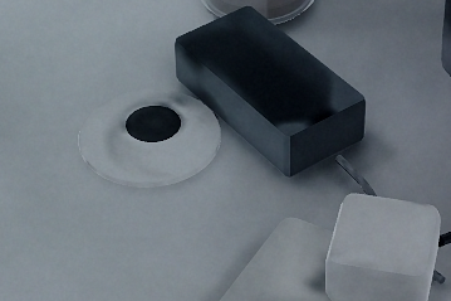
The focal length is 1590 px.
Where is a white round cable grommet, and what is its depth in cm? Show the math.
Location: (171, 149)
Opposite edges: (78, 138), (221, 138)
Apparent size = 221 - 78 = 143 px
Real size ~ 7.4 cm
Depth = focal length * real size / apparent size = 1590 * 7.4 / 143 = 82.3 cm
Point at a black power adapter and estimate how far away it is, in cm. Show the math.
Location: (254, 58)
Opposite edges: (233, 129), (304, 49)
Apparent size = sqrt((304 - 233)**2 + (129 - 49)**2) = 107 px
Real size ~ 5.6 cm
Depth = focal length * real size / apparent size = 1590 * 5.6 / 107 = 83.2 cm
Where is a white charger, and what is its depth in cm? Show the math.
Location: (378, 244)
Opposite edges: (329, 245), (435, 261)
Apparent size = sqrt((435 - 329)**2 + (261 - 245)**2) = 107 px
Real size ~ 4.6 cm
Depth = focal length * real size / apparent size = 1590 * 4.6 / 107 = 68.4 cm
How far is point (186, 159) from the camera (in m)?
0.81
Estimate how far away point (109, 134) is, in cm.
82.6
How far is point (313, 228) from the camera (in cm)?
72.9
